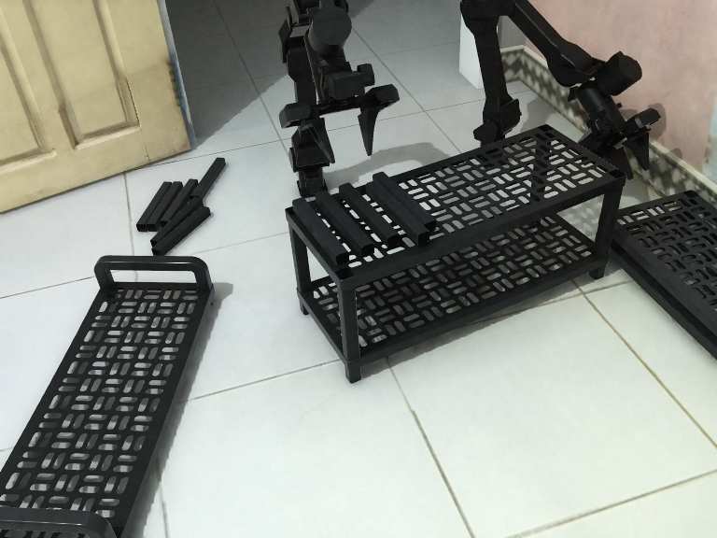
Of the black perforated rack at [627, 245] and the black bar at [201, 191], the shallower in depth is the black perforated rack.
Relative to the camera, point [392, 4] sits at a depth of 8 feet.
The camera sees point [8, 457] at a depth of 4 feet.
Point [476, 360] has a depth from the camera of 4 feet.
Between point [671, 305] and point [696, 151], the object deeper in the scene is point [696, 151].
Point [503, 169] has a depth from the camera of 4 feet.
In camera coordinates, point [587, 472] has a depth of 3 feet.
